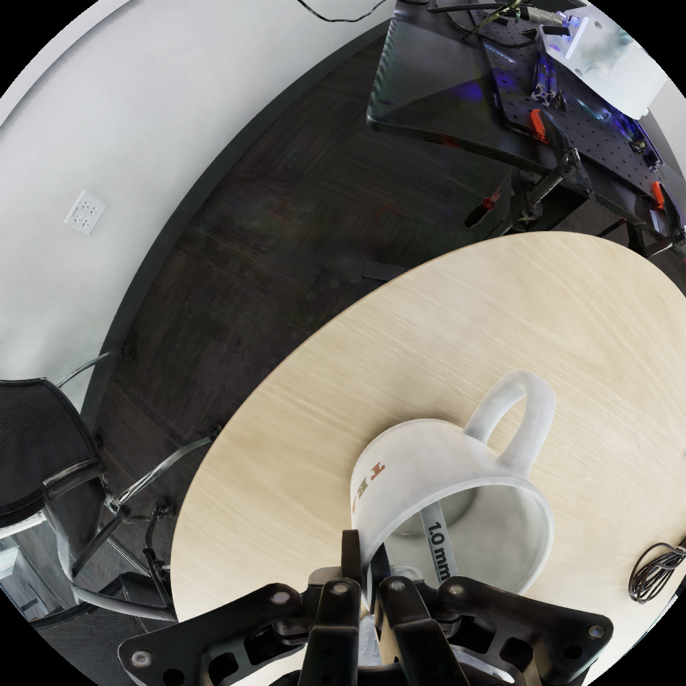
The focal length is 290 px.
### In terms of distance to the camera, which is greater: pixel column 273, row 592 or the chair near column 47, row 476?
The chair near column 47, row 476.

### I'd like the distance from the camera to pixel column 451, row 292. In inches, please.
8.1 inches.

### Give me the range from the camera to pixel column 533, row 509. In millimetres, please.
99 millimetres.

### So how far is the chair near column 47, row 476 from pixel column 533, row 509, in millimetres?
798 millimetres.

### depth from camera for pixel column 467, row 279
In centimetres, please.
20.6 centimetres.

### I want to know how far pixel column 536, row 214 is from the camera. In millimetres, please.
245 millimetres.

